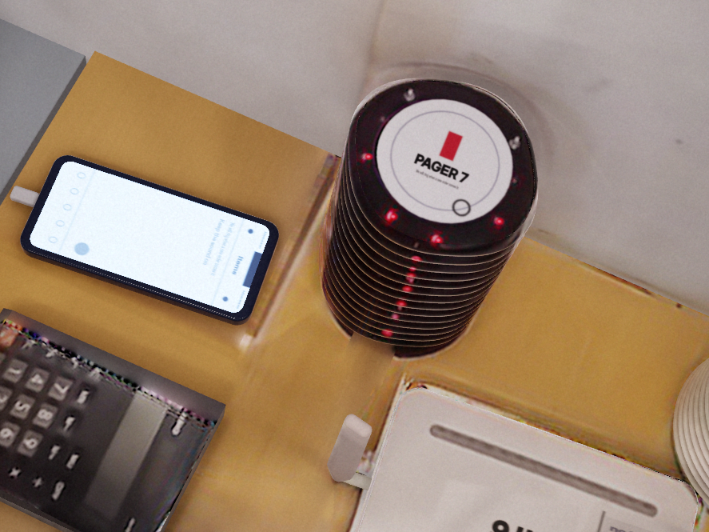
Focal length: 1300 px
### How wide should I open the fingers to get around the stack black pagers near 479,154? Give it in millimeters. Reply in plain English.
98 mm wide.

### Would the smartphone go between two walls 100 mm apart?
Yes

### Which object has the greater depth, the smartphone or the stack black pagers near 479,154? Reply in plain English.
The smartphone is the farther one.

